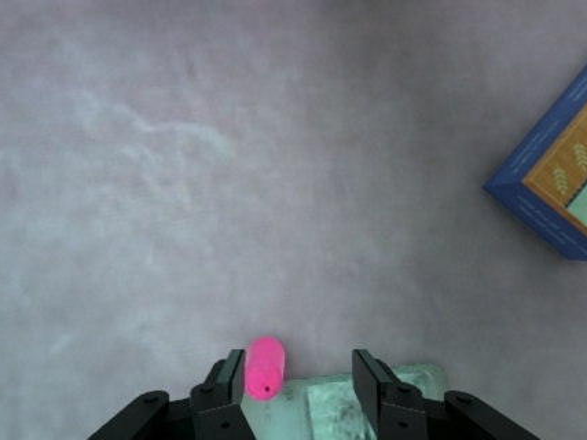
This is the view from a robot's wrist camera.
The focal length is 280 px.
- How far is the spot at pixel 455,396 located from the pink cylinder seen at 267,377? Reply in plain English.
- ~12.5 cm
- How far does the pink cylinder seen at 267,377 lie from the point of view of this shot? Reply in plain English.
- The camera is 18.8 cm from the pink cylinder seen at 267,377.
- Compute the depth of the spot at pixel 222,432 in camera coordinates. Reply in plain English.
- Close to 7.2 cm.
